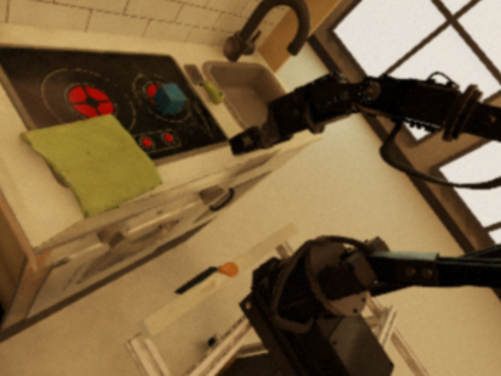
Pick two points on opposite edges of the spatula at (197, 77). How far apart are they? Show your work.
Actual span ~ 9.4 cm
Edges: (184, 64), (221, 101)
Span in pixels = sqrt((221 - 184)**2 + (101 - 64)**2) = 52 px
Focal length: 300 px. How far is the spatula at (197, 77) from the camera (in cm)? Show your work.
Distance = focal length * actual span / span in pixels = 300 * 9.4 / 52 = 54.2 cm
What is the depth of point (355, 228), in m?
2.020
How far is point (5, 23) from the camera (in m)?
0.363
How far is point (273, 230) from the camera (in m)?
1.529
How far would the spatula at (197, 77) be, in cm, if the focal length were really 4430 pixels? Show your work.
Distance = focal length * actual span / span in pixels = 4430 * 9.4 / 52 = 800.8 cm
